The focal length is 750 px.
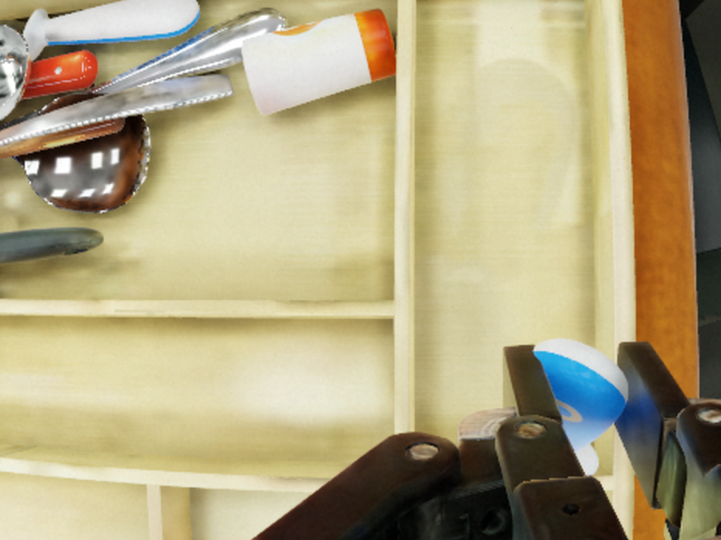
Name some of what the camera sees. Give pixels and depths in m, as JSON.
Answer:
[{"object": "red knife", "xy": [76, 65], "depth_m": 0.314}, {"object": "white cylindrical container", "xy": [338, 65], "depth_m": 0.287}]

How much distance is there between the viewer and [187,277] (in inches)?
12.37

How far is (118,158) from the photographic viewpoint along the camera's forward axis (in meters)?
0.318

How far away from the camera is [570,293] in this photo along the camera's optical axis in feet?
0.971

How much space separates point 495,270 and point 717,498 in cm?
20.9

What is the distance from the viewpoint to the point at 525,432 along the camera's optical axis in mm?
119

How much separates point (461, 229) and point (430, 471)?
0.201 meters

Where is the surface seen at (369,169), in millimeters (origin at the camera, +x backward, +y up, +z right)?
(-309, 42, 3)

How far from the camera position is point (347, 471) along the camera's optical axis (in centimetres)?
11.1

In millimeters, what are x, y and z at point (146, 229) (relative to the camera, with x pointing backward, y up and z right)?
(-318, 18, -94)

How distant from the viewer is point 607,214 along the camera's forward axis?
0.271 metres

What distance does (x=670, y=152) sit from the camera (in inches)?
17.77

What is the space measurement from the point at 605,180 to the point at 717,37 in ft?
2.442

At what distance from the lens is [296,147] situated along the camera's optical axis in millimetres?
314
